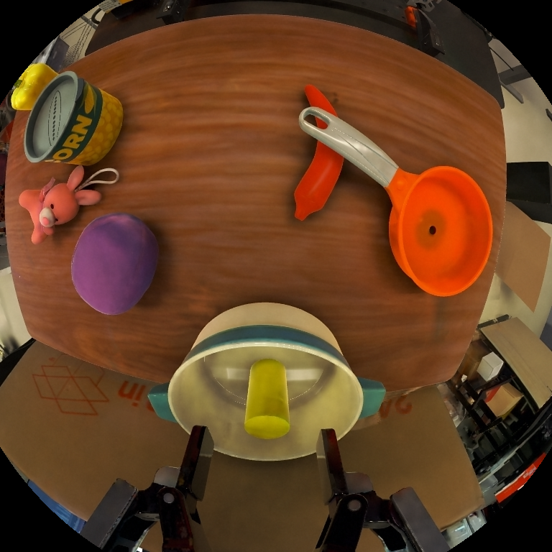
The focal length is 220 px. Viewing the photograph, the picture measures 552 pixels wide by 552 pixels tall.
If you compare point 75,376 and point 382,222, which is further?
point 75,376

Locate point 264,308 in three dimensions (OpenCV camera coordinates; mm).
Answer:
(-7, 21, 140)

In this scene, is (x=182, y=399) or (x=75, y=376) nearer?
(x=182, y=399)

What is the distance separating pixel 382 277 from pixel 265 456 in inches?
6.74

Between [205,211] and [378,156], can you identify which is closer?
[378,156]

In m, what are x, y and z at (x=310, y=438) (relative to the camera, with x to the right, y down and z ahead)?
(0.028, 0.131, 0.147)

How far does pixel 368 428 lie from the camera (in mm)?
174

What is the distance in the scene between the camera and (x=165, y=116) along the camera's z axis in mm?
118

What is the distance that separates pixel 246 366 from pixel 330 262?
0.352 feet

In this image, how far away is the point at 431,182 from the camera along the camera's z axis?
0.422 ft

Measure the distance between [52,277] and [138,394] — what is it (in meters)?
0.16

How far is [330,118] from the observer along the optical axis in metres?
0.10

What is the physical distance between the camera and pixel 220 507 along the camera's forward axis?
0.10 metres

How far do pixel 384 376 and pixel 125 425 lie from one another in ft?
0.88

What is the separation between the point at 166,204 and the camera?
0.451 ft

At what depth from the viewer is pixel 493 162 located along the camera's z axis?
12.3 centimetres

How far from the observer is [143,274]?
0.12 m
